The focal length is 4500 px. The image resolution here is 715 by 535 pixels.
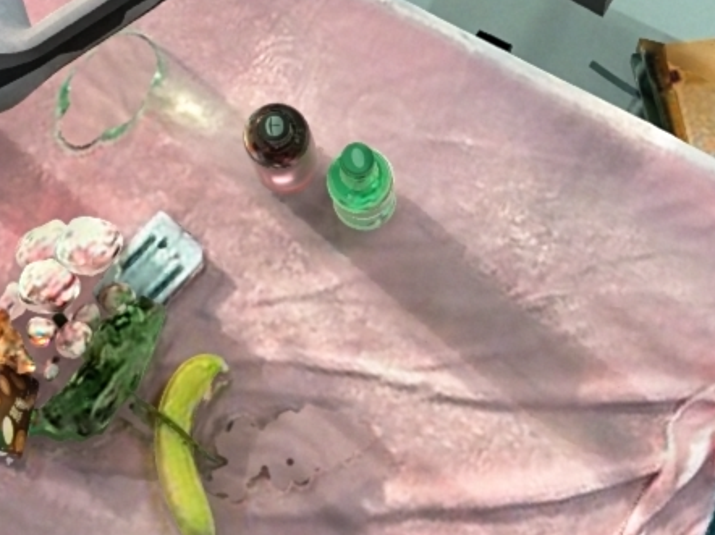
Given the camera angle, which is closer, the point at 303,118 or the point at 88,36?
the point at 88,36

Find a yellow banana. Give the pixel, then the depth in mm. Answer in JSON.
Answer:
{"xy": [172, 461], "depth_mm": 4308}

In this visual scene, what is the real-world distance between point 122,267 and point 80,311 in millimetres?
71

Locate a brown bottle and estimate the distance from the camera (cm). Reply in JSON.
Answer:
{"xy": [287, 157], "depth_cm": 423.4}

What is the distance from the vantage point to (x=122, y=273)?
14.305 ft

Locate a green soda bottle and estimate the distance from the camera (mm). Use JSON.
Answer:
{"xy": [356, 202], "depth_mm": 4236}

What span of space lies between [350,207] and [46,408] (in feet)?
1.178

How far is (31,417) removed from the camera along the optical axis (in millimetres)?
4329

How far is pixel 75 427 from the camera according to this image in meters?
4.322

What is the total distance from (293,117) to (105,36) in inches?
14.87

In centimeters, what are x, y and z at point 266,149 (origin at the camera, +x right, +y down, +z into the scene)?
(-8.6, -11.1, 422.6)

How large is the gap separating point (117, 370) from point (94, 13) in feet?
1.836

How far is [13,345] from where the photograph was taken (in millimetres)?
4314

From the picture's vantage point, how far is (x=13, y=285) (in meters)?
4.342

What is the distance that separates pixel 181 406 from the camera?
431.8 cm

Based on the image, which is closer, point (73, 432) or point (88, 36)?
point (88, 36)

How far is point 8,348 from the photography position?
4.315 metres

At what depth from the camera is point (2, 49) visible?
3.884 metres

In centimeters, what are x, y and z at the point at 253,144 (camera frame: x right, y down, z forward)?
(-9.8, -11.6, 423.3)

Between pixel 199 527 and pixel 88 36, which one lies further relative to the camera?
pixel 199 527

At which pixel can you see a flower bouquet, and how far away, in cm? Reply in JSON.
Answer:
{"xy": [118, 364], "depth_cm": 431.9}
